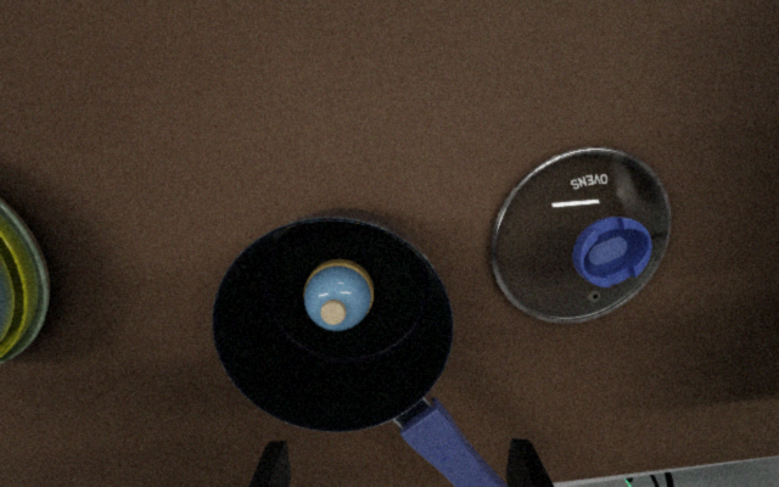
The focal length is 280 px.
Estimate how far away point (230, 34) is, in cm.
22.7
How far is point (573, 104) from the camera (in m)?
0.248
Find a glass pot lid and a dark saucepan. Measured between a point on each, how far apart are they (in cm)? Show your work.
Glass pot lid: at (560, 242), depth ≈ 25.1 cm
Dark saucepan: at (312, 382), depth ≈ 26.1 cm
Difference in the image plane ≈ 25.6 cm
Depth difference = 26.1 − 25.1 = 1.0 cm
Distance = √(difference in the image plane² + depth difference²) = √(25.6² + 1.0²) = 25.6 cm
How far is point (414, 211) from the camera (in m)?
0.266
